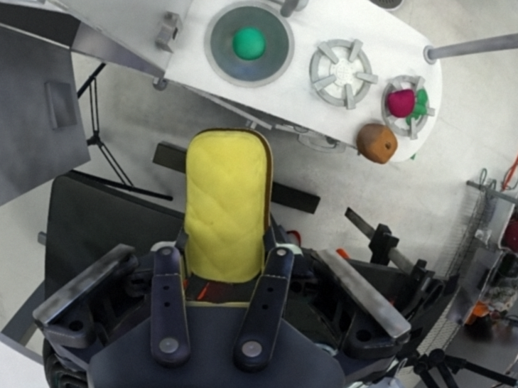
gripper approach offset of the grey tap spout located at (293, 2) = 241 mm
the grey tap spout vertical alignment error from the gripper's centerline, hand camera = Up by 199 mm
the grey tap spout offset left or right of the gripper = Right by 79 mm
